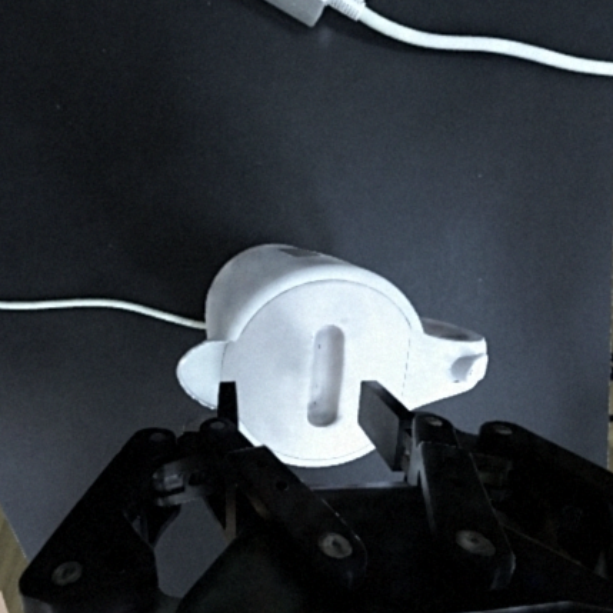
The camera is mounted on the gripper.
In this image, the spot at (246, 176) is behind the spot at (602, 495) by roughly 25.6 centimeters.
Between the spot at (85, 46) and the power strip cable near (410, 35), the one that comes first in depth is the spot at (85, 46).
The range from the camera to the spot at (267, 565) is 6.7 centimeters.
For the spot at (555, 143) versus the spot at (376, 516), the deeper object is the spot at (555, 143).
Seen from the camera, the spot at (453, 475) lies at a depth of 9.3 centimeters.
